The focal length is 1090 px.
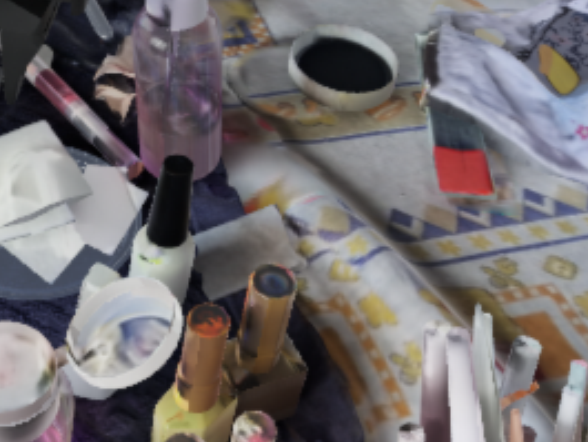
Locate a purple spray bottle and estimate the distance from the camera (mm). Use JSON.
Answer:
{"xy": [169, 83], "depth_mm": 505}

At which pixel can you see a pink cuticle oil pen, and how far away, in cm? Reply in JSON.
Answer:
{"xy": [47, 85], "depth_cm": 57.5}

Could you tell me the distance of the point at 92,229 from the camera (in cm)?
52.0

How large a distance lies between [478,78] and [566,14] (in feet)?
0.38

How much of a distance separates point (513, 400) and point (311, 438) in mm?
178

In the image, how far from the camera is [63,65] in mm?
602

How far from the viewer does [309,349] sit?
493 mm

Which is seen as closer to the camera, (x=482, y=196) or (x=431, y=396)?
(x=431, y=396)

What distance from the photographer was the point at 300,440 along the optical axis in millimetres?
468

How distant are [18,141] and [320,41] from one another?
20.8 centimetres

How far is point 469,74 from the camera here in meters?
0.63

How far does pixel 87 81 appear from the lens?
1.952 feet

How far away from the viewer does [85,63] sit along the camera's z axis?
1.984ft

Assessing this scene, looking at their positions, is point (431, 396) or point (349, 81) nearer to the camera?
point (431, 396)

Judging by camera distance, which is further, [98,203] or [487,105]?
[487,105]

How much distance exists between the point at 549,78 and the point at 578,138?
0.06 meters

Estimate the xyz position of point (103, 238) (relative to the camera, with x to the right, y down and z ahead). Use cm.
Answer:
(-9.1, 0.8, 52.0)

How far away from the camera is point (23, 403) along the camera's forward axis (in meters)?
0.37

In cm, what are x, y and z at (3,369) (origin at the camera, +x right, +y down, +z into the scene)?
(-10.1, 5.2, 38.3)
